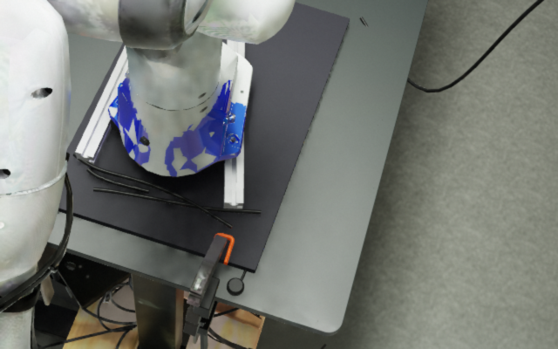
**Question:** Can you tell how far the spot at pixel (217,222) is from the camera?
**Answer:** 1.18 m

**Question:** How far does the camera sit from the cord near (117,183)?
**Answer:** 1.18 m

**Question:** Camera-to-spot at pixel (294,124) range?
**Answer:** 1.26 m

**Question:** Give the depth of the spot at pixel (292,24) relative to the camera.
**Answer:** 1.34 m

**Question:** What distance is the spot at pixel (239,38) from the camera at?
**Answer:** 0.88 m

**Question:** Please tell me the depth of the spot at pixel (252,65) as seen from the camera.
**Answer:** 1.30 m

